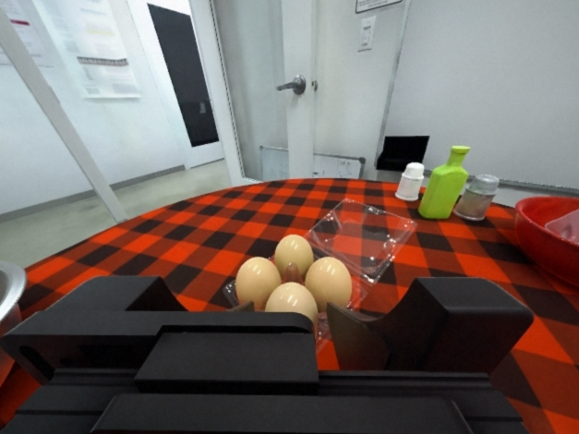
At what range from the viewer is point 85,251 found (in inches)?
11.64

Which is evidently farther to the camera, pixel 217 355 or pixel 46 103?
pixel 46 103

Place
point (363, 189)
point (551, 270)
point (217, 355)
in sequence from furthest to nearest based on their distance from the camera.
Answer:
point (363, 189)
point (551, 270)
point (217, 355)

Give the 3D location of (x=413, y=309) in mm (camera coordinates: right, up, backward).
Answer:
(33, -25, -49)

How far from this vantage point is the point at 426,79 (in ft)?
2.77

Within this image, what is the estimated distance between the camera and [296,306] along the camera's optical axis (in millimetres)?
132

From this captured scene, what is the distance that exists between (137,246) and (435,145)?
1238 mm

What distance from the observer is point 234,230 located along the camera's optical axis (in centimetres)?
32.7

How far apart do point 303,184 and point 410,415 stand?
0.48 metres

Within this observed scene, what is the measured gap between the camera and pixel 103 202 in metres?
1.15

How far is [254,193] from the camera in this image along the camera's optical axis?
0.46m

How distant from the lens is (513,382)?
0.14m

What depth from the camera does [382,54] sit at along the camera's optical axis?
89.9cm

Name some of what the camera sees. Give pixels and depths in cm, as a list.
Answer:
- green bottle [450,189]: 29.7 cm
- white shaker [411,193]: 37.9 cm
- translucent shaker [471,199]: 31.0 cm

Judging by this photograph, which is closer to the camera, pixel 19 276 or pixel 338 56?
pixel 19 276

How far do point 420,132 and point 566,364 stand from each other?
3.482ft

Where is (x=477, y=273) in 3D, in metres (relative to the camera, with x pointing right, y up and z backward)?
(0.230, -0.069, -0.227)

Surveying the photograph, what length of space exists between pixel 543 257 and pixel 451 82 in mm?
962
